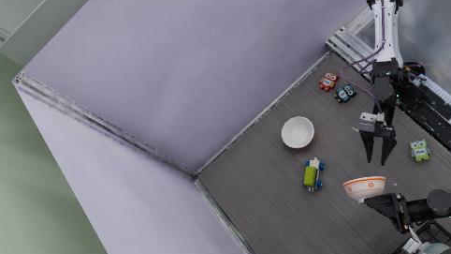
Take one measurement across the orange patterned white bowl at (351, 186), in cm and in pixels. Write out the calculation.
Actual size ≈ 9.7 cm
Edge pixels: (348, 193), (384, 186)
Apparent size = √((384 - 348)² + (193 - 186)²) = 37 px
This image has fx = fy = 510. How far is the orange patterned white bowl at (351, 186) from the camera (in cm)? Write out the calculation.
Distance from the camera = focal length × actual size / apparent size = 510 × 9.7 / 37 = 133.7 cm
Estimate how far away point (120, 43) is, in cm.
135.9
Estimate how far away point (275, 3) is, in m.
1.610
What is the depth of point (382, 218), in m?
1.635
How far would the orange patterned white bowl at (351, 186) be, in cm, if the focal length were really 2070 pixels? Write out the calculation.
Distance from the camera = focal length × actual size / apparent size = 2070 × 9.7 / 37 = 542.7 cm
